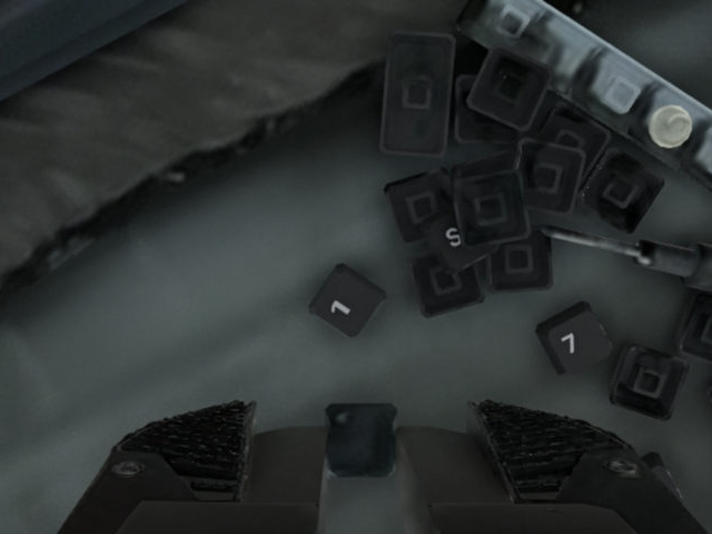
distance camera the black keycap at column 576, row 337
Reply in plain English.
From where the picture was taken, the black keycap at column 576, row 337 is about 19cm away.
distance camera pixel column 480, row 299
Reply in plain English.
From where the picture was taken, pixel column 480, row 299 is about 19cm away.
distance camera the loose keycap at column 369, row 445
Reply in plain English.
From where the picture was taken, the loose keycap at column 369, row 445 is about 17cm away.
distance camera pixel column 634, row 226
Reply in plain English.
From where the picture was taken, pixel column 634, row 226 is about 19cm away.
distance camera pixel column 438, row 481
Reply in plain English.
From where the picture was taken, pixel column 438, row 481 is about 12cm away.
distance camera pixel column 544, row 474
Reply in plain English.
From where the picture was taken, pixel column 544, row 474 is about 12cm away.
